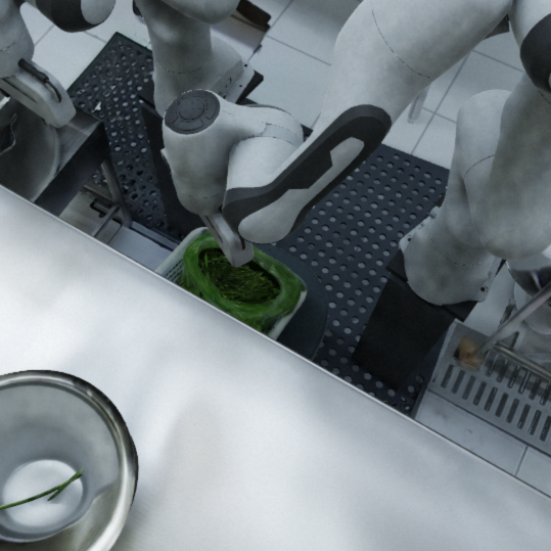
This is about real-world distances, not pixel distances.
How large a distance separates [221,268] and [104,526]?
71.6 centimetres

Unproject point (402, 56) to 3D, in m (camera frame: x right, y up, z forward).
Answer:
(0.123, 0.213, 0.641)

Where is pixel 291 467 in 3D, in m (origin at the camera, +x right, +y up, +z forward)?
(0.019, -0.219, 0.764)

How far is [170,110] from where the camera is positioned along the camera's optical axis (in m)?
0.811

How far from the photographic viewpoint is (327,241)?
1.836 m

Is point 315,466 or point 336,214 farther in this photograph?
point 336,214

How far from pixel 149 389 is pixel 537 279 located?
3.581 feet

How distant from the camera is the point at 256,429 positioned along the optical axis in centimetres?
78.0

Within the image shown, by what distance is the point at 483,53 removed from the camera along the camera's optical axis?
6.997 feet

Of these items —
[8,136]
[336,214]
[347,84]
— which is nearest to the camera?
[347,84]

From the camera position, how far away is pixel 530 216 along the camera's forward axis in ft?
2.751

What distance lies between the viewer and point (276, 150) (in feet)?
2.665

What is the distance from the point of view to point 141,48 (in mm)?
2087

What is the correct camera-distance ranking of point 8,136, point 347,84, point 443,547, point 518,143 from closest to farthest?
1. point 347,84
2. point 443,547
3. point 518,143
4. point 8,136

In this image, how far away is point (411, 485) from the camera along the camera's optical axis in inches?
29.94

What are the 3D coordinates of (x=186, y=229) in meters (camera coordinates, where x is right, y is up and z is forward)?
(-0.237, 0.123, 1.773)

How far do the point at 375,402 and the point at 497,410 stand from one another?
98.6cm

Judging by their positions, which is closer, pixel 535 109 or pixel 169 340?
pixel 535 109

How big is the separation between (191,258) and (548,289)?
0.682m

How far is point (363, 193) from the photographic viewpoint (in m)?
1.892

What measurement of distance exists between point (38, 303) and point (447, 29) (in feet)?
1.873

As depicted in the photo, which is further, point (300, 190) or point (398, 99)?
point (300, 190)

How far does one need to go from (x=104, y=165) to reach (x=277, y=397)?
3.119 feet
